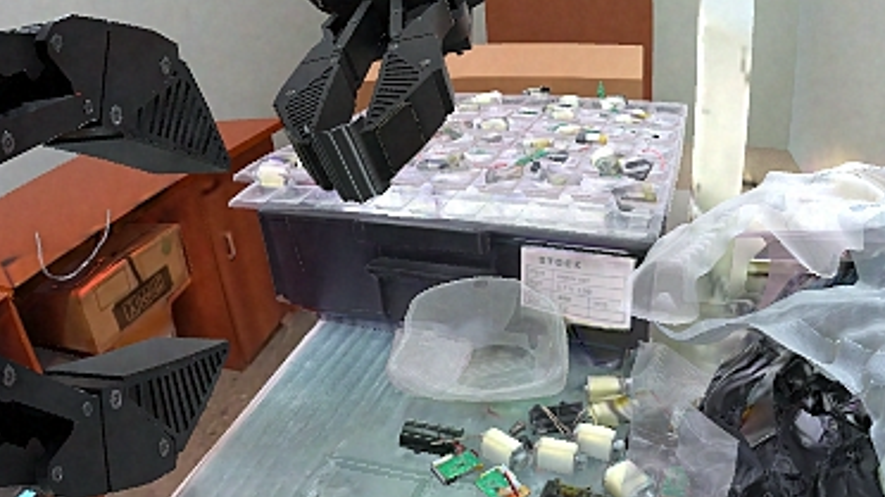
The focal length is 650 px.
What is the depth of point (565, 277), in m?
0.45
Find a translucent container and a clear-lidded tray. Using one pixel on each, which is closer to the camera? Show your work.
Translucent container: pixel (491, 338), depth ~ 47.2 cm
Clear-lidded tray: pixel (555, 146), depth ~ 57.0 cm
Comparison: 47.2 < 57.0
Closer to the camera: translucent container
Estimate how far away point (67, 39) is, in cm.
10.5
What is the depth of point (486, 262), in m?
0.47
